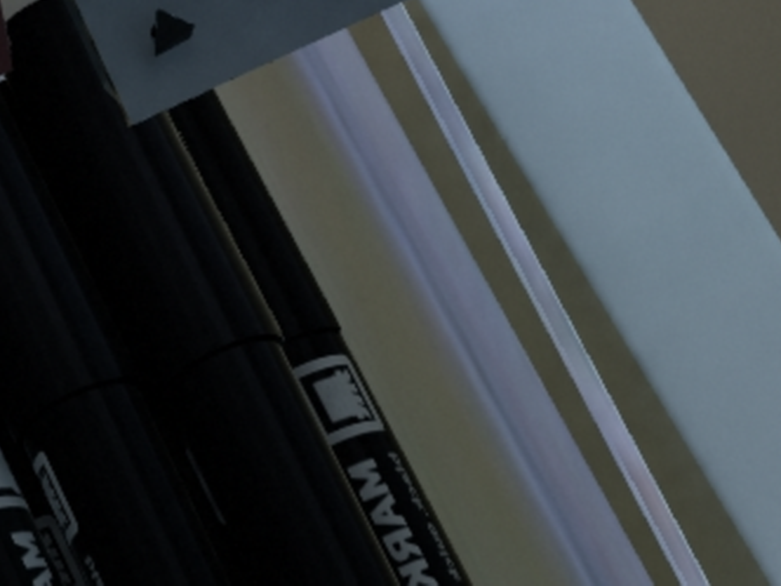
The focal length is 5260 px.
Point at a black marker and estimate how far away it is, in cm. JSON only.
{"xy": [156, 523], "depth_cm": 54.9}
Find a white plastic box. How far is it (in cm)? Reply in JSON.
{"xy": [314, 142], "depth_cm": 55.0}
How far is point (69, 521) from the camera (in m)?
0.553
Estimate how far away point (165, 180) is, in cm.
56.6
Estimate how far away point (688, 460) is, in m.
0.529
